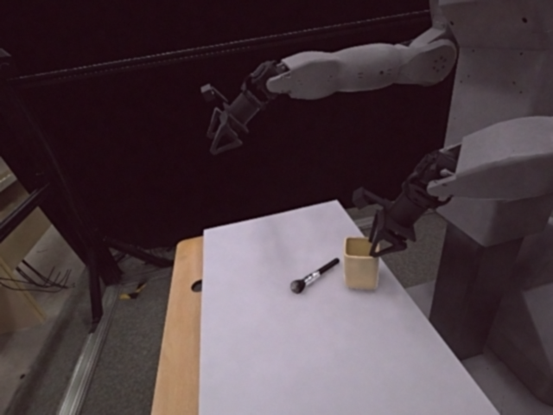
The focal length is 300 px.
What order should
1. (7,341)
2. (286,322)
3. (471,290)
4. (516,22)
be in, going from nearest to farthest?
1. (516,22)
2. (286,322)
3. (471,290)
4. (7,341)

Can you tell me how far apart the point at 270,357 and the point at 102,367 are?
114.0cm

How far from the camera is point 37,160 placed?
1360mm

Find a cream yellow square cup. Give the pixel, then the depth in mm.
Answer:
[353,250], 778 mm

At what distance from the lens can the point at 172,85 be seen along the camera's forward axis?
145.3 centimetres

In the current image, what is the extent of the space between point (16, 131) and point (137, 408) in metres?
1.258

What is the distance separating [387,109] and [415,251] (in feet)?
2.723

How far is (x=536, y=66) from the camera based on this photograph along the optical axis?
0.470 metres

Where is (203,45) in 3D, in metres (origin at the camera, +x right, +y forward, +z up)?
(-0.337, 1.390, 0.748)

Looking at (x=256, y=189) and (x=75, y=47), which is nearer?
(x=75, y=47)

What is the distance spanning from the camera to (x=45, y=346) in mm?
1503

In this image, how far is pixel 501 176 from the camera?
44.3cm

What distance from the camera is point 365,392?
547 millimetres

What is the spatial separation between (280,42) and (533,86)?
1079 mm

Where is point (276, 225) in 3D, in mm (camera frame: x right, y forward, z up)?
(1, 1035, -61)

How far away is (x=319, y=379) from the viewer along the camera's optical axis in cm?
57.6

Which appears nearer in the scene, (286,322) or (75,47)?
(286,322)

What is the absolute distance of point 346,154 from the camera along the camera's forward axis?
187.6cm
